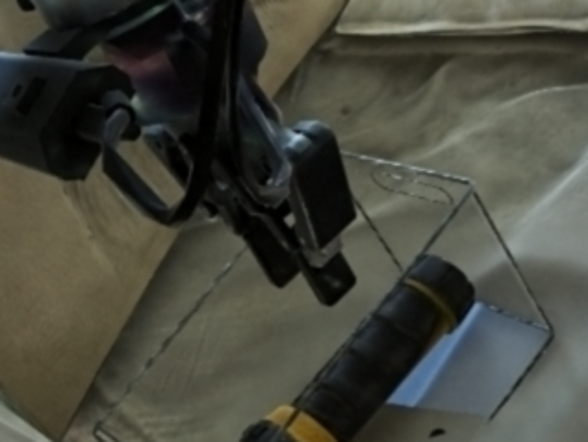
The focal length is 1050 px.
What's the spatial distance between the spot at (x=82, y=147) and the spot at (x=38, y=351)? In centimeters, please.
42.0cm

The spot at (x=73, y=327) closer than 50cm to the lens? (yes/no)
no

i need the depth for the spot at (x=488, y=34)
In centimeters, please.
92.7cm

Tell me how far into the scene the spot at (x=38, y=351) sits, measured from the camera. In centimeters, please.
75.6cm

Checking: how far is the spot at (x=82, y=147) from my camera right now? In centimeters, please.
37.0cm

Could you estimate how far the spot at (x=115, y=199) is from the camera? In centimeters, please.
81.1cm

